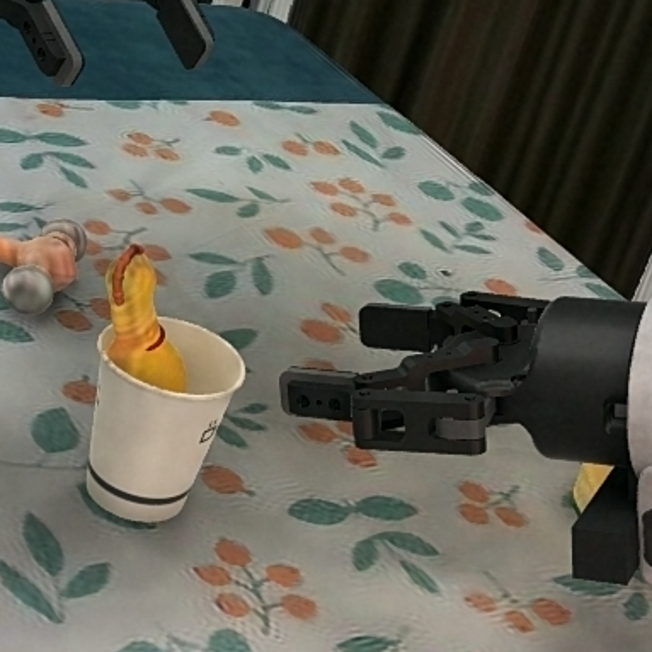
Looking through the camera, the light orange toy hammer at (36, 273) is about 105.7 centimeters away.
Measured from the camera, the closer of the white paper cup at (171, 436) and the spot at pixel (332, 247) is the white paper cup at (171, 436).
Measured in 3D, the distance from the white paper cup at (171, 436) to the light orange toy hammer at (36, 273) is 20.5 centimeters.
